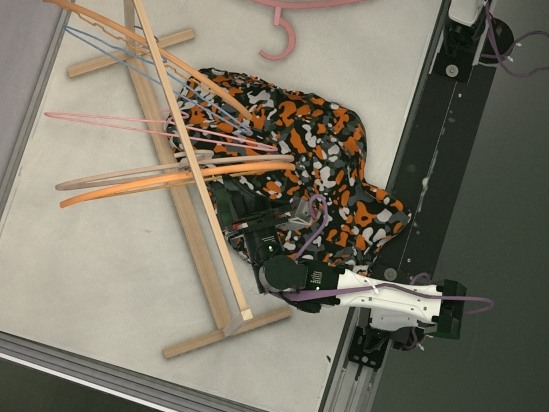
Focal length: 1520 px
Tell me if the wooden clothes rack at pixel (207,276) is nearer to the camera than 4 metres. Yes or no?
Answer:
yes
Using depth, how far is the beige hanger at pixel (67,186) from the spot at pixel (364,146), in m?
Answer:
0.68
How much distance separates the camera from the spot at pixel (14,39), in m?
Answer:
2.61
Depth to the orange notched hanger at pixel (143,40), please. (in m)
Answer:
2.55
Is the pink hanger at pixel (46,114) out past 1.4 metres from the camera? Yes or no?
Answer:
yes
Depth reading at the beige hanger at pixel (67,186), in m?
Answer:
2.57
Find the depth of the spot at pixel (415,290). (in m)
Answer:
2.56
Estimate how far from the lens the blue wire hanger at pixel (109,45) is. (in m)
Answer:
2.62
